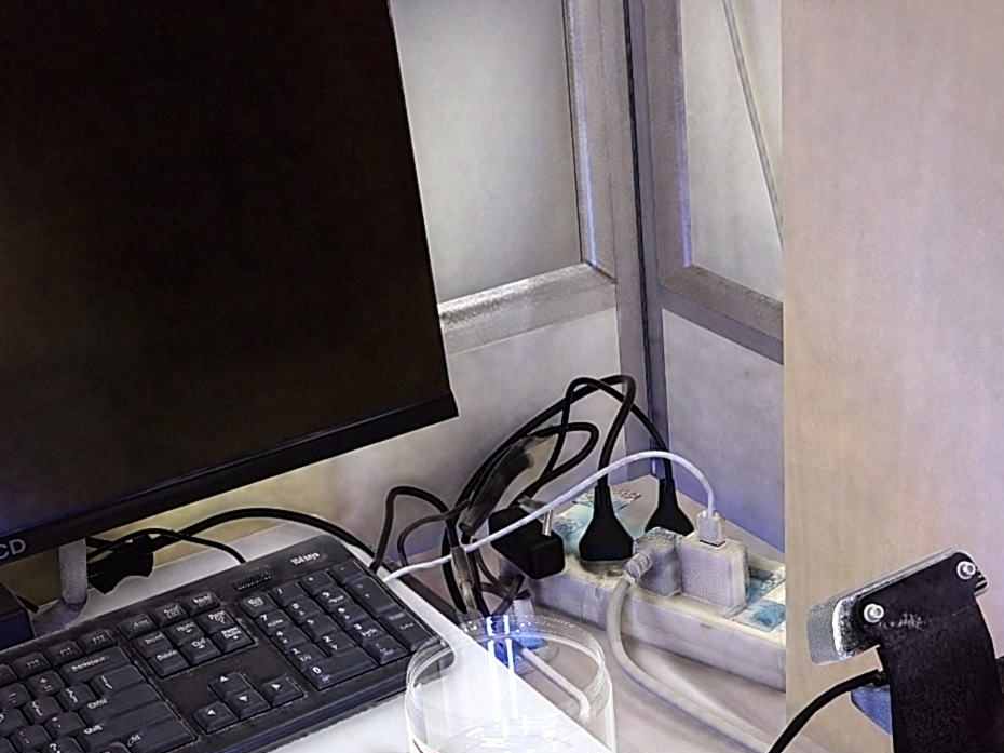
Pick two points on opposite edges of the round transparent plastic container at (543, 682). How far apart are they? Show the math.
Actual size ≈ 10.0 cm
Opposite edges: (408, 735), (614, 717)
Apparent size = sqrt((614 - 408)^2 + (735 - 717)^2) = 207 px
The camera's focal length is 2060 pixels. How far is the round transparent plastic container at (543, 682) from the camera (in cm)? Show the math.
Distance from the camera = focal length * actual size / apparent size = 2060 * 10.0 / 207 = 99.5 cm
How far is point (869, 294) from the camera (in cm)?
99.6
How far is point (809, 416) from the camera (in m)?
1.066
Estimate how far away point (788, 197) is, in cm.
102.5
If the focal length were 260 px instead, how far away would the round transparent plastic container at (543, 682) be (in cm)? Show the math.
Distance from the camera = focal length * actual size / apparent size = 260 * 10.0 / 207 = 12.6 cm
